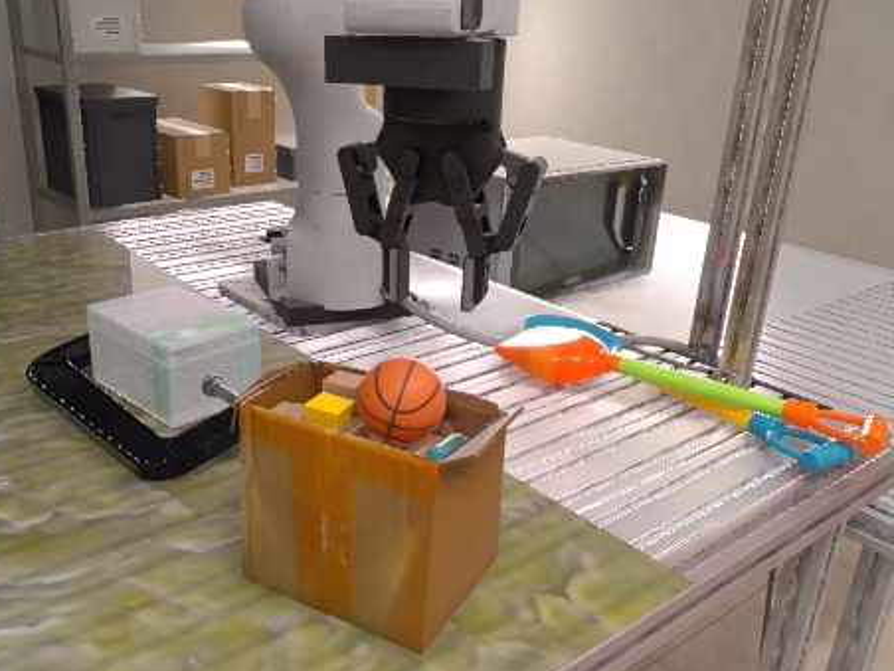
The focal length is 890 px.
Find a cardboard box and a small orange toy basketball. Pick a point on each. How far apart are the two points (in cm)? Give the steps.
Cardboard box: at (315, 541), depth ≈ 61.8 cm
Small orange toy basketball: at (408, 412), depth ≈ 59.1 cm
Offset across the image ≈ 11.1 cm
Depth offset = 61.8 - 59.1 = 2.7 cm
Total distance = √(offset across the image² + depth offset²) = √(11.1² + 2.7²) = 11.4 cm
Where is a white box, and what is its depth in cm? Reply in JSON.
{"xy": [153, 337], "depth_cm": 85.9}
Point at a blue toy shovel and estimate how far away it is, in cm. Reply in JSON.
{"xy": [815, 460], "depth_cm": 81.5}
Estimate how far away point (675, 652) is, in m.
1.704
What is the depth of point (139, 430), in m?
0.823
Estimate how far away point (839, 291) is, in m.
1.688
